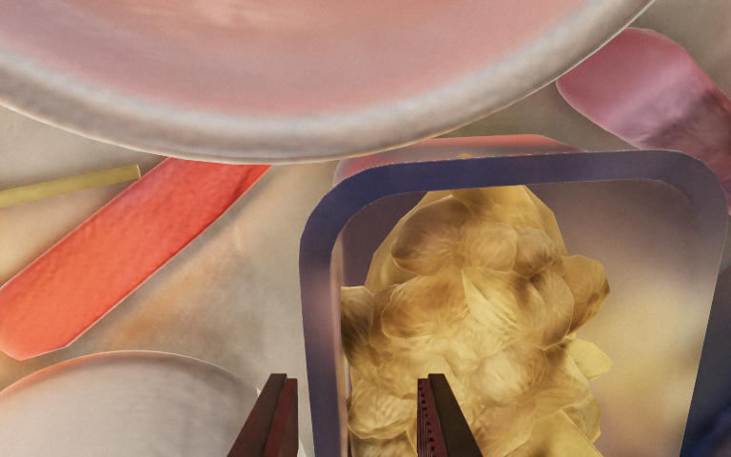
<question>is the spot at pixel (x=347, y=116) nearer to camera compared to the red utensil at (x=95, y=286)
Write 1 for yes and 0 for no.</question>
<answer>1</answer>
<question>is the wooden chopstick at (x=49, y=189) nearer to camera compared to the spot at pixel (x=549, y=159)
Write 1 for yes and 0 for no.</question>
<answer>0</answer>
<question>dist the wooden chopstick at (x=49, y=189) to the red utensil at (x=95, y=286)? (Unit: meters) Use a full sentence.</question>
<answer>The actual distance between the wooden chopstick at (x=49, y=189) and the red utensil at (x=95, y=286) is close to 0.039 m.</answer>
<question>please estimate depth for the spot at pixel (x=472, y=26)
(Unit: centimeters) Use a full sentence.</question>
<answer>From the viewpoint of this photo, the spot at pixel (x=472, y=26) is 13.6 cm away.</answer>
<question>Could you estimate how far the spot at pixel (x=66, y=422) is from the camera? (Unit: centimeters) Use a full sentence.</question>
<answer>From where the picture was taken, the spot at pixel (x=66, y=422) is about 22.9 cm away.</answer>
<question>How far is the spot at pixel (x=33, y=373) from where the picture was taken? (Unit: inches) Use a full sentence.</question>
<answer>Looking through the camera, the spot at pixel (x=33, y=373) is about 10.3 in away.</answer>
